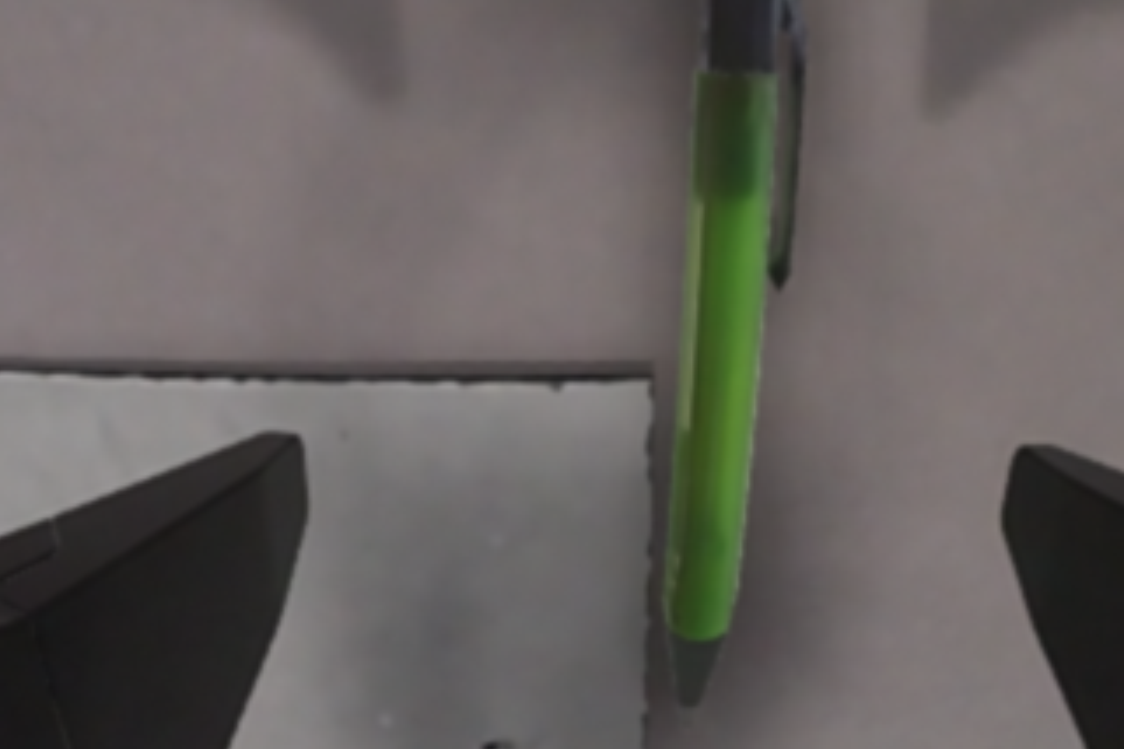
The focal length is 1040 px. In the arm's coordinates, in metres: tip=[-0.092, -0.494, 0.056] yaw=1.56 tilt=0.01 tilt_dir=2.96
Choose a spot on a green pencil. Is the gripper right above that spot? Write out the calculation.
Green pencil: pixel (709, 386)
Going straight down, the gripper lands at: (641, 326)
Error right in the image ≈ 0.010 m
Error up in the image ≈ -0.005 m
Image right, in the arm's axes = (cos(yaw), sin(yaw)) = (cos(1.56), sin(1.56)) = (0.011, 1.000)
Image up, in the arm's axes = (-sin(yaw), cos(yaw)) = (-1.000, 0.011)
Move = error right * image right + error up * image up = 0.010 * (0.011, 1.000) + (-0.005) * (-1.000, 0.011) = (0.005, 0.010) m
New position = tip + move = (-0.092, -0.494) + (0.005, 0.010) = (-0.087, -0.484) m
Distance to move = sqrt(0.005^2 + 0.010^2) = 0.011 m
Lined up (within 0.02 m)? 0.011 < 0.02, so yes
